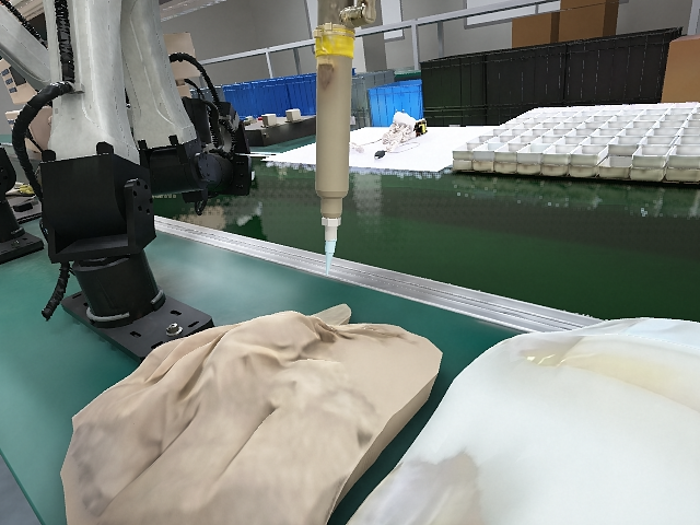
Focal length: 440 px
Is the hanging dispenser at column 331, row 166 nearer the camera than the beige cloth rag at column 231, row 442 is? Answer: no
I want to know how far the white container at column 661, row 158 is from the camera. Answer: 58.5 centimeters
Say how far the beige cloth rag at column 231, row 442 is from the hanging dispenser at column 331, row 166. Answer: 19.1 centimeters
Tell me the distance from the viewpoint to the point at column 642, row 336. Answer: 24.6 centimeters
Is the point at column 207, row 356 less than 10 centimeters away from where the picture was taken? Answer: no
